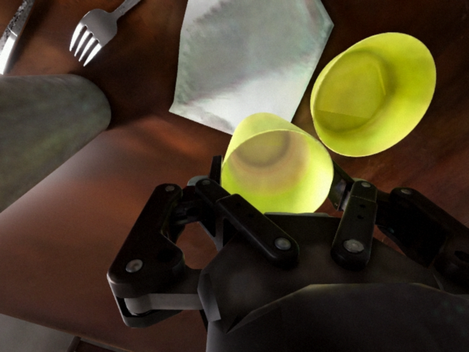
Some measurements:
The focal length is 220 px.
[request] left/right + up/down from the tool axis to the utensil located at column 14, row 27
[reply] The offset is 0.241 m to the left and 0.098 m up.
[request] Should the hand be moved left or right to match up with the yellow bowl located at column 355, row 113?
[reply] That's right.
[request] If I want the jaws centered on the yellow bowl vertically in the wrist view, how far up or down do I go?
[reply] You need 0.010 m up.
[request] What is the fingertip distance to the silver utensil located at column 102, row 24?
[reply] 0.211 m from the fingertips.
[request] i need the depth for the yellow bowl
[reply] About 0.276 m from the camera.
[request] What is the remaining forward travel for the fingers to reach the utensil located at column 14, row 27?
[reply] The utensil located at column 14, row 27 is 0.109 m ahead.
